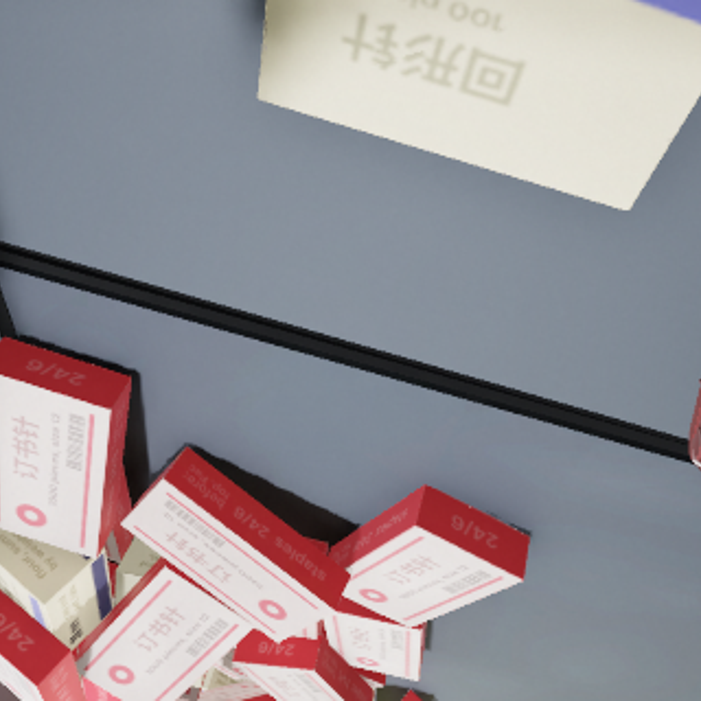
### Along the hand's own axes, what displacement gets it to the red-white box located at (143, 653)? In cm, please. Answer in a sentence.
Measured from the fingertips in the gripper frame, the red-white box located at (143, 653) lies 6.4 cm to the left, 18.2 cm down and 14.8 cm forward.

### On the wrist camera, does the arm need to shift up or down to be pointed dead at the cream box located at (77, 594)? Answer in a sentence.
In my own camera frame, to point at the cream box located at (77, 594) I have to go down.

### to reach pixel (557, 590) the gripper should move how much each direction in its frame
In cm, please. Answer in a sentence.
Seen from the gripper's frame, the fingertips reach pixel (557, 590) by moving 8.0 cm to the right, 15.0 cm down and 14.0 cm forward.

### how far sideways is the cream box located at (77, 594) from the tool tip
In cm, please. Answer in a sentence.
Seen from the wrist camera, the cream box located at (77, 594) is offset from the fingertips by 8.1 cm to the left.

### remaining fingertip advance to the cream box located at (77, 594)? In cm, please. Answer in a sentence.
Ignoring sideways offset, the cream box located at (77, 594) is ahead of the fingertips along the gripper's axis by 13.9 cm.

